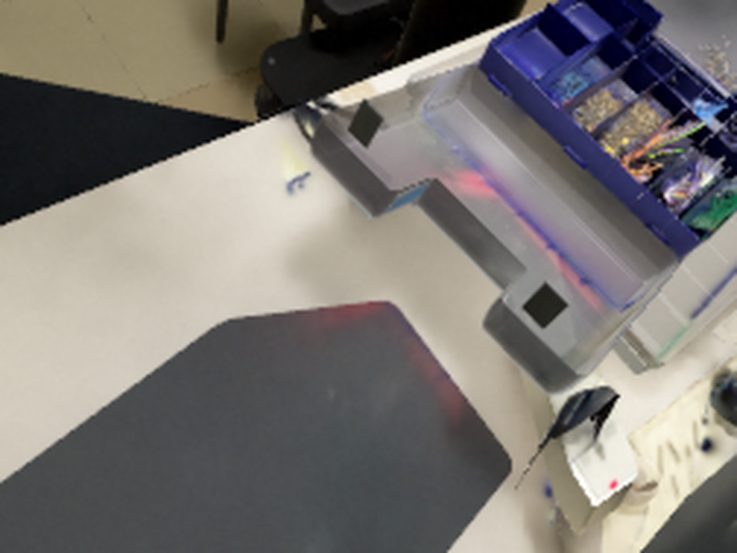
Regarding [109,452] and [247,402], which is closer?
[109,452]

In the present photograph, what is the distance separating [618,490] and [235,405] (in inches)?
10.45

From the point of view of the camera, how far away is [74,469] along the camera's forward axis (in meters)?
0.487

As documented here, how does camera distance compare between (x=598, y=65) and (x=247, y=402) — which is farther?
(x=598, y=65)

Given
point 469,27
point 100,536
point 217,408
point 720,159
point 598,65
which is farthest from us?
point 469,27

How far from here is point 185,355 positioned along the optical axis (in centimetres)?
53.7

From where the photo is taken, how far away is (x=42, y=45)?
1.610 meters

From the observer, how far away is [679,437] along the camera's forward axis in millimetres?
557

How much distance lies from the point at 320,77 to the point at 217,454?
2.866 feet

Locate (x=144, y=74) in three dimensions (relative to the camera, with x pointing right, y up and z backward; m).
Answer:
(-0.507, 0.461, -1.635)

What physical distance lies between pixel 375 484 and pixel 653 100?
16.12 inches

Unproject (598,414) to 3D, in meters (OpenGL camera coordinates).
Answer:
(0.157, -0.093, -0.495)

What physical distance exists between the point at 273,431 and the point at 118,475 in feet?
0.340

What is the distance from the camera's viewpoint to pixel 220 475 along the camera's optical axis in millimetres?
505

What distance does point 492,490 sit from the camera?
0.542 m

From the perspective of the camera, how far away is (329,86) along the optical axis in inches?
48.90

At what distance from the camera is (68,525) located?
0.473 metres
